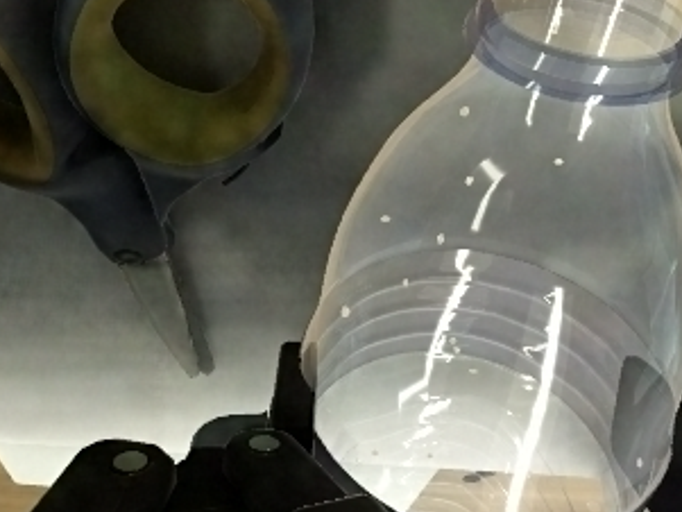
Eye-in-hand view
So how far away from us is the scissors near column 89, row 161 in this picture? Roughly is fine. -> About 0.16m
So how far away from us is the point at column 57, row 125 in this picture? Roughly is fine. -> About 0.15m
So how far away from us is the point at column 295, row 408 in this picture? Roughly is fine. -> About 0.14m
